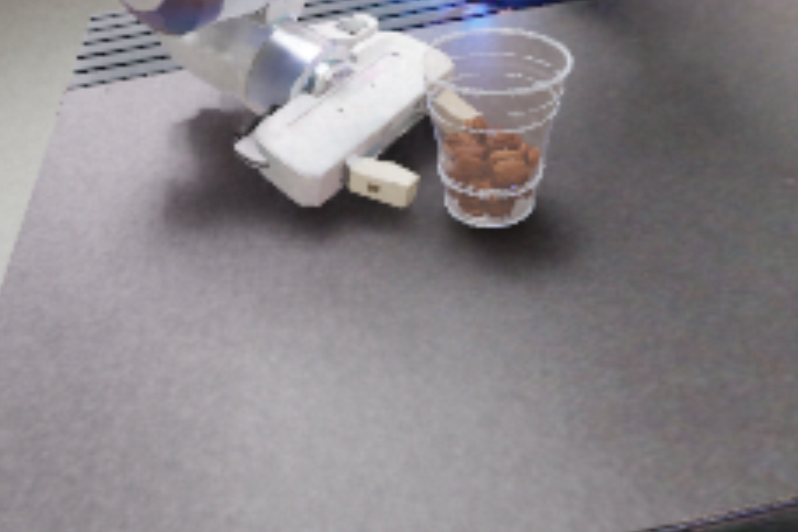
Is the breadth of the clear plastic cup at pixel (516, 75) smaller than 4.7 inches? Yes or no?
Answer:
yes
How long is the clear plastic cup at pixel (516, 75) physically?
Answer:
roughly 5.5 inches
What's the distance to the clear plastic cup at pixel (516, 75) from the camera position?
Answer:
roughly 19.7 inches
